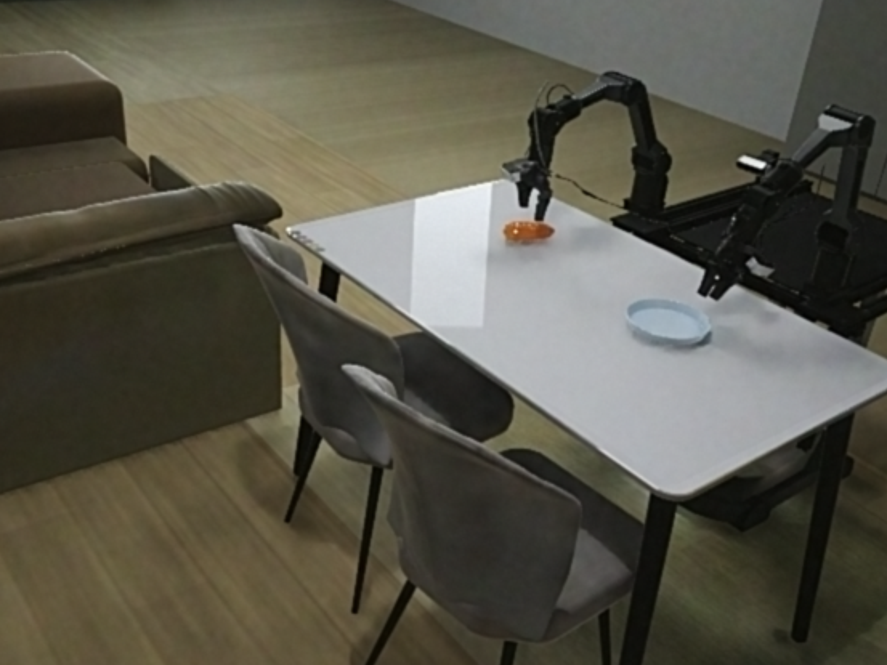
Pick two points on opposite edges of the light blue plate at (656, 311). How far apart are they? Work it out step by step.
True size ≈ 17.4 cm
Edge pixels: (627, 317), (710, 326)
Apparent size = sqrt((710 - 627)^2 + (326 - 317)^2) = 83 px
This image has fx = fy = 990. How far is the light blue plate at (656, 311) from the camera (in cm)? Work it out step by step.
Depth = focal length * true size / apparent size = 990 * 17.4 / 83 = 207.5 cm
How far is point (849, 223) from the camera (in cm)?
220.7
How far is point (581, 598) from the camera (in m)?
1.781
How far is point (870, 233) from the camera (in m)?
2.832
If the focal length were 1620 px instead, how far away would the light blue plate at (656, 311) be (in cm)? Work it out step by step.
Depth = focal length * true size / apparent size = 1620 * 17.4 / 83 = 339.6 cm
